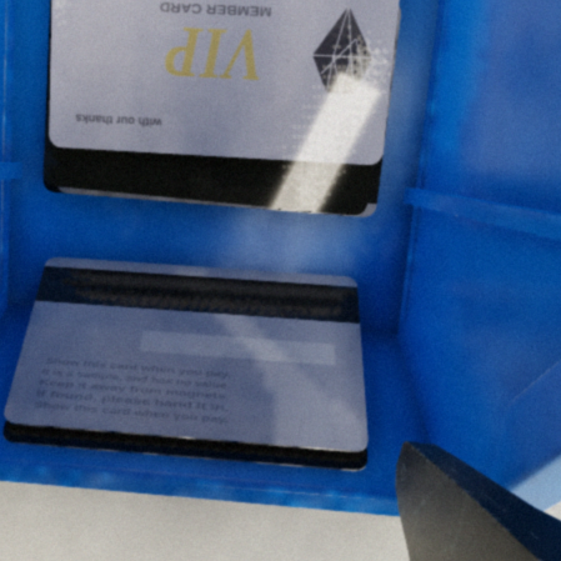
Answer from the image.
does the spot at <542, 88> sit closer to the lens than the white grey card at <215, 375> does yes
Does the camera see the spot at <504, 526> at a greater distance than the spot at <297, 416>? no
Depth to the spot at <179, 106>, please. A rough figure will do. 20 cm
does the camera sit more than 10 cm from the spot at <234, 494> yes
I want to know how far the spot at <224, 270> is from the camera. A rough figure will do. 21 cm
Depth estimate for the spot at <146, 311>, please. A rough figure will do. 20 cm
